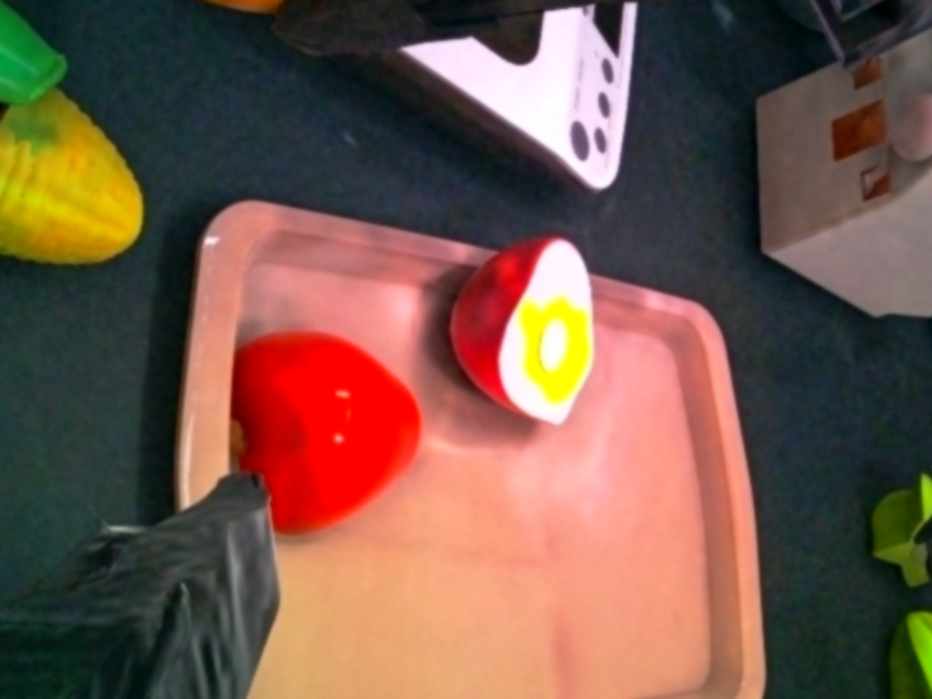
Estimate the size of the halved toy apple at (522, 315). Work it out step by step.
Real size: about 5.0 cm
Edge pixels: (522, 242), (522, 413)
Apparent size = 413 - 242 = 171 px
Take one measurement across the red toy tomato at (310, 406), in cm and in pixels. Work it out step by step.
Real size: about 5.1 cm
Edge pixels: (268, 332), (367, 506)
Apparent size = sqrt((367 - 268)^2 + (506 - 332)^2) = 200 px
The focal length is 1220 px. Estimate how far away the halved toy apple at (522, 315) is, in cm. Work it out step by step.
Distance = focal length * real size / apparent size = 1220 * 5.0 / 171 = 35.7 cm
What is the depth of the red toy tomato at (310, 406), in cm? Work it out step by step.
Distance = focal length * real size / apparent size = 1220 * 5.1 / 200 = 31.1 cm
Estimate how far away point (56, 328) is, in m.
0.284
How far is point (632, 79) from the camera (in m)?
0.479
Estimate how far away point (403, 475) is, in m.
0.344
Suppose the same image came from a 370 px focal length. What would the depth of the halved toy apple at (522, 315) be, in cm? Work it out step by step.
Distance = focal length * real size / apparent size = 370 * 5.0 / 171 = 10.8 cm
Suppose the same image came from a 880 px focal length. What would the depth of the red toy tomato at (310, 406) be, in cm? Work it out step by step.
Distance = focal length * real size / apparent size = 880 * 5.1 / 200 = 22.4 cm
